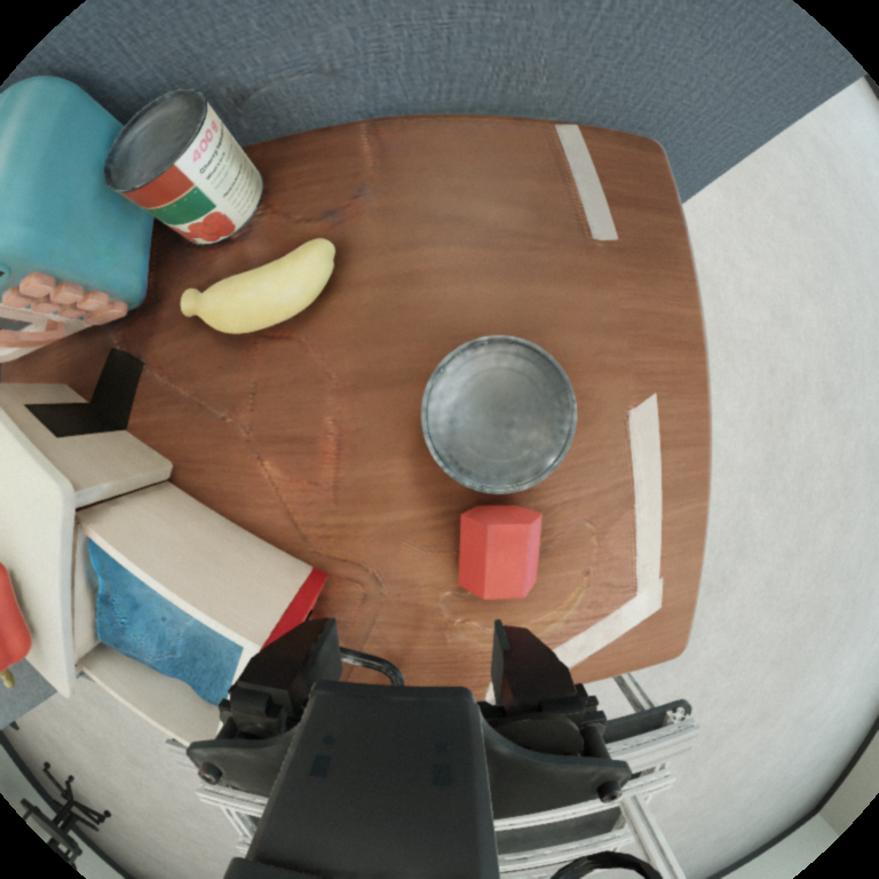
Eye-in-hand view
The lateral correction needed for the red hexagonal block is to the right.
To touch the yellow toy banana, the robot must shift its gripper 3 inches left, 5 inches up and 3 inches forward.
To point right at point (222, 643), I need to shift 5 inches left and 2 inches down.
